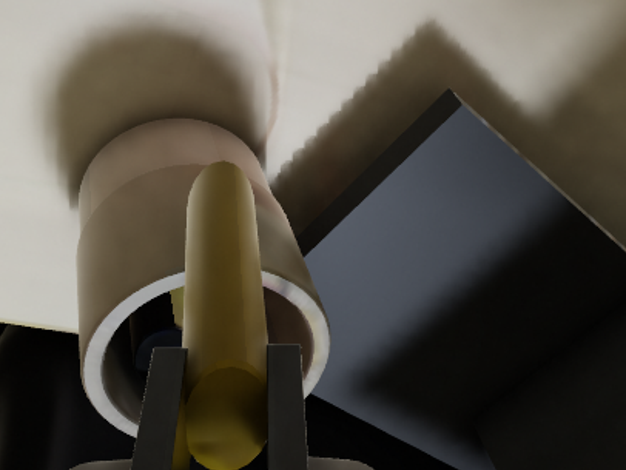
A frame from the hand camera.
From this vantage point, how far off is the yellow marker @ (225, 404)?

15.3 centimetres.

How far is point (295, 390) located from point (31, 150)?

24.4 centimetres.

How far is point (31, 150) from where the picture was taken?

35.2 centimetres.

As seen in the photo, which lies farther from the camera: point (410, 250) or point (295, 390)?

Point (410, 250).

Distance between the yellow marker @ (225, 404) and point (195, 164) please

18.3 centimetres.

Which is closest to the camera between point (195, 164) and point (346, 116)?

Point (195, 164).

